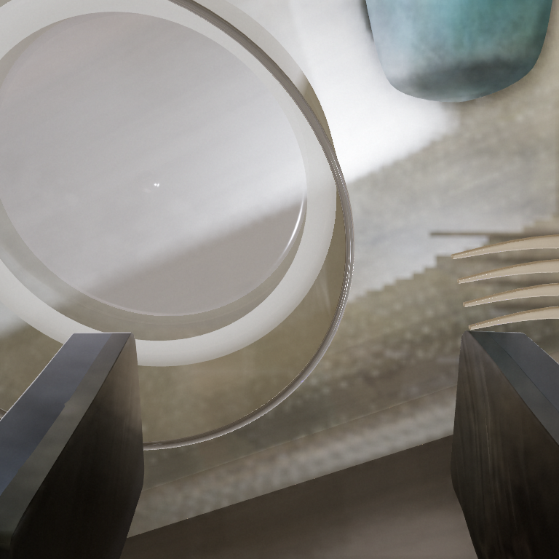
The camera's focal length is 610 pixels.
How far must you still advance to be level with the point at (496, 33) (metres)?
0.075 metres
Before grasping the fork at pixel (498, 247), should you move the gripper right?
Yes
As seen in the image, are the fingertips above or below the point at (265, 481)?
Above
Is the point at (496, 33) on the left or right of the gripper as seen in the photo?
Right
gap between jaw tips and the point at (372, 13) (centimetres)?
9.2 centimetres
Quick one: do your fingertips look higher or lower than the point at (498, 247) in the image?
Lower
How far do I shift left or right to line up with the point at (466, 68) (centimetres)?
Right 4.0 centimetres
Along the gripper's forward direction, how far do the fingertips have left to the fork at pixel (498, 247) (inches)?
3.3 inches
